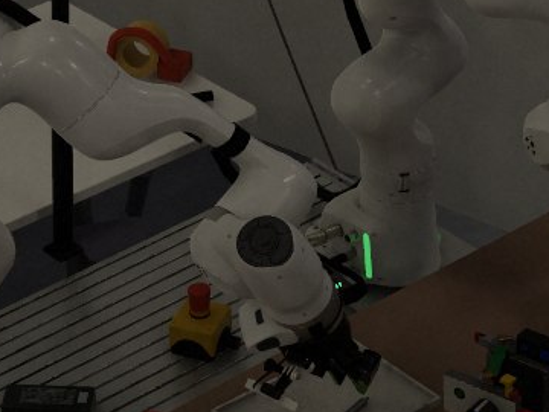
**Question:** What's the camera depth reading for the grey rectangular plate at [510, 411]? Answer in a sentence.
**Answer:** The distance from the camera to the grey rectangular plate at [510, 411] is 276 centimeters.

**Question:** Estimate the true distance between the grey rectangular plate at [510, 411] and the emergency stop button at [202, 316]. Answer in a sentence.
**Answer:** The 3D distance between the grey rectangular plate at [510, 411] and the emergency stop button at [202, 316] comes to 72 centimeters.

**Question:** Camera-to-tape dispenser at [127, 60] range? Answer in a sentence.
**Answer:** From the lens, the tape dispenser at [127, 60] is about 396 centimeters away.

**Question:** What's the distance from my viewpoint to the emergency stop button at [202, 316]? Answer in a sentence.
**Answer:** The depth of the emergency stop button at [202, 316] is 337 centimeters.

